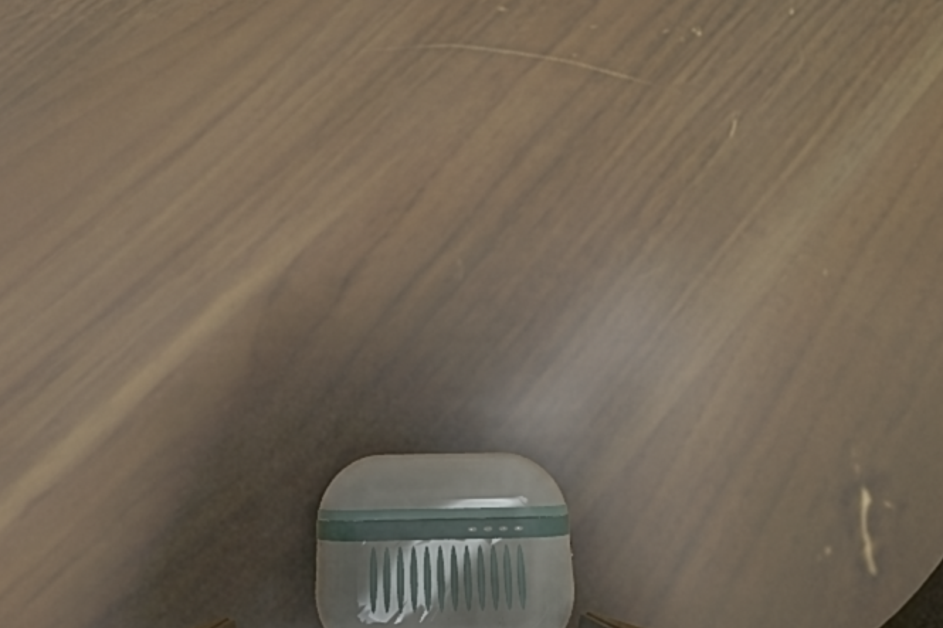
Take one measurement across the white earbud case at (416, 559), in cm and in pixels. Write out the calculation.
Actual size ~ 5.9 cm
Endpoints: (316, 561), (572, 556)
Size in pixels = sqrt((572 - 316)**2 + (561 - 556)**2) = 256 px
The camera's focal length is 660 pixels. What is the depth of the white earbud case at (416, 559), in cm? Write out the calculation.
Depth = focal length * actual size / size in pixels = 660 * 5.9 / 256 = 15.2 cm
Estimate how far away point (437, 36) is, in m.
0.217
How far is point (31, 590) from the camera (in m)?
0.165
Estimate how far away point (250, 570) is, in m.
0.167
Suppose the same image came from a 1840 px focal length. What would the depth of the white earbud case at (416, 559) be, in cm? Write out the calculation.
Depth = focal length * actual size / size in pixels = 1840 * 5.9 / 256 = 42.4 cm
